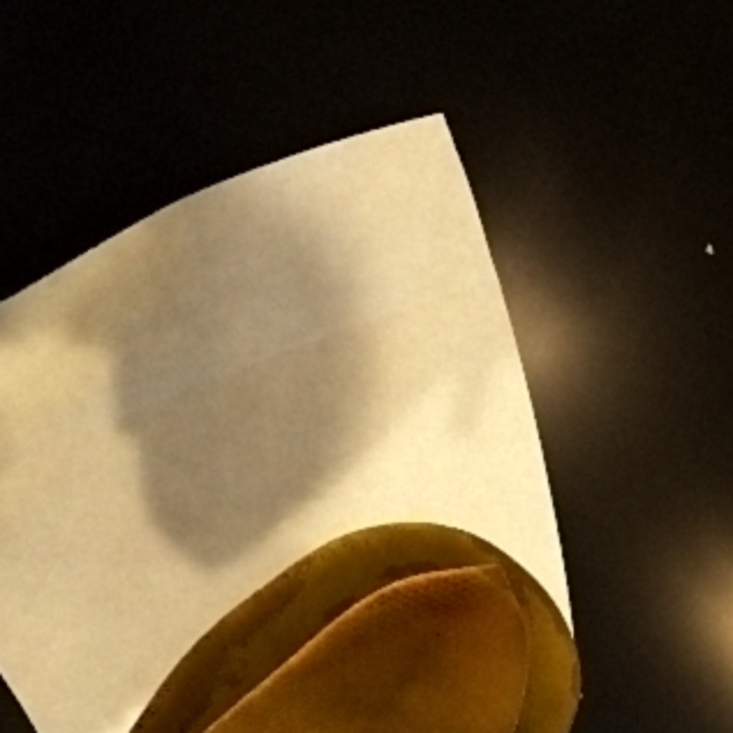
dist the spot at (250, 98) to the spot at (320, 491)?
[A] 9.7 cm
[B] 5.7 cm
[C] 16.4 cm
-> [A] 9.7 cm
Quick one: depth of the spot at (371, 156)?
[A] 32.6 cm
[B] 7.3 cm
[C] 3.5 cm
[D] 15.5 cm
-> [D] 15.5 cm
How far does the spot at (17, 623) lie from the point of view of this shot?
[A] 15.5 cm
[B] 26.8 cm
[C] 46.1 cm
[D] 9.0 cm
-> [A] 15.5 cm
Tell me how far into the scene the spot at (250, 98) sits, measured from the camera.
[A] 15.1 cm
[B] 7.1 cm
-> [A] 15.1 cm
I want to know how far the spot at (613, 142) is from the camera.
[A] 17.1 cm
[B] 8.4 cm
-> [A] 17.1 cm
